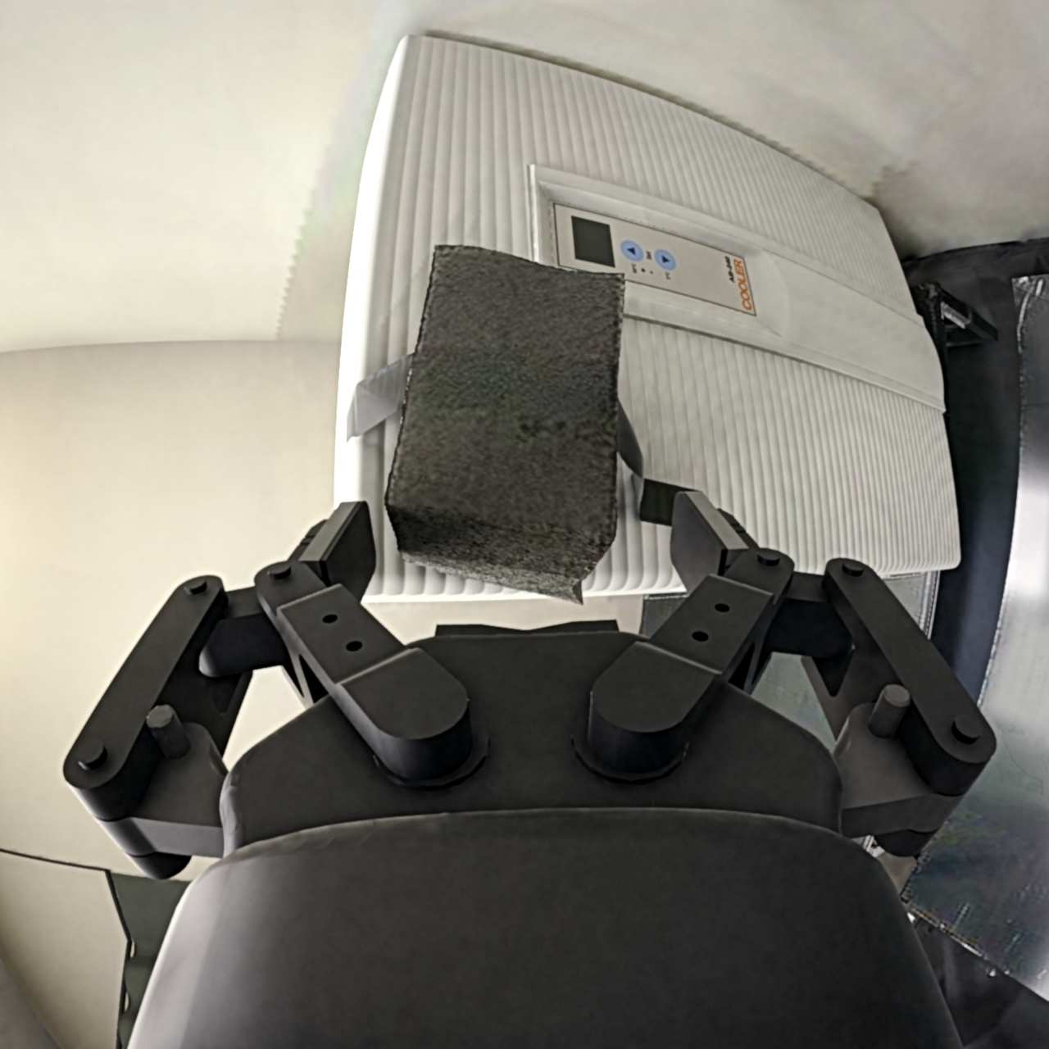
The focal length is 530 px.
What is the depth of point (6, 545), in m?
0.795
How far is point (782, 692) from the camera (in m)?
0.563
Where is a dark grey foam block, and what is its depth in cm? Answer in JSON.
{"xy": [503, 333], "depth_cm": 14.8}
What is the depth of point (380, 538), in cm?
19.2
